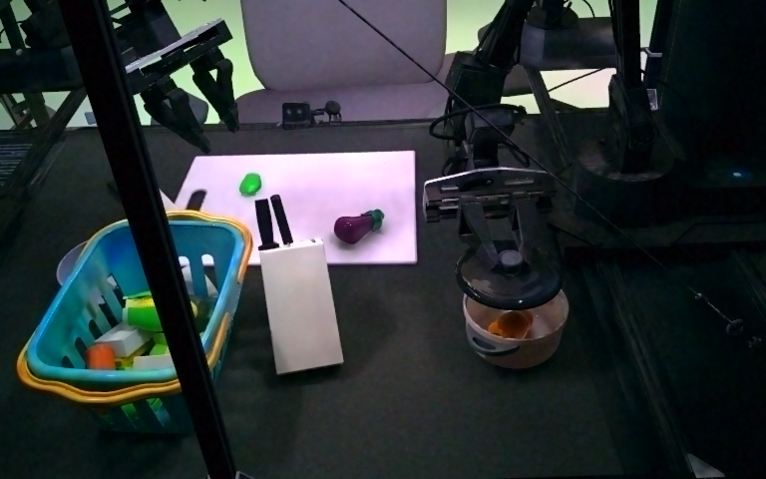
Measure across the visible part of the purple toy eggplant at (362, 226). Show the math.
True size ~ 7.0 cm
Edges: (334, 233), (382, 222)
Size in the image = sqrt((382 - 334)**2 + (233 - 222)**2) = 49 px
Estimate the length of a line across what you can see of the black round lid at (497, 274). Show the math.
True size ~ 11.6 cm
Edges: (454, 274), (563, 274)
Size in the image = 563 - 454 = 109 px
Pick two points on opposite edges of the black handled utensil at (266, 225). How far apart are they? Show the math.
True size ~ 5.6 cm
Edges: (264, 198), (269, 249)
Size in the image = sqrt((269 - 264)**2 + (249 - 198)**2) = 51 px
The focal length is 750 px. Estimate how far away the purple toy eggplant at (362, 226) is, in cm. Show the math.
Distance = focal length * true size / size in the image = 750 * 7.0 / 49 = 107.1 cm
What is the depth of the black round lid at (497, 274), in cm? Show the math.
Distance = focal length * true size / size in the image = 750 * 11.6 / 109 = 79.8 cm
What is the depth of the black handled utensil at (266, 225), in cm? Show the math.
Distance = focal length * true size / size in the image = 750 * 5.6 / 51 = 82.4 cm
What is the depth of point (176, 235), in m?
0.875
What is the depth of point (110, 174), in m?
1.204
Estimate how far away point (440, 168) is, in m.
1.177
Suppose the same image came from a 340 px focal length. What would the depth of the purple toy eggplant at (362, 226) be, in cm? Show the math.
Distance = focal length * true size / size in the image = 340 * 7.0 / 49 = 48.6 cm
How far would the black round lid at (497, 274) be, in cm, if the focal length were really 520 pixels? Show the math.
Distance = focal length * true size / size in the image = 520 * 11.6 / 109 = 55.3 cm
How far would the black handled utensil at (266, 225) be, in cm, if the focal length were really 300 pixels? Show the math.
Distance = focal length * true size / size in the image = 300 * 5.6 / 51 = 32.9 cm
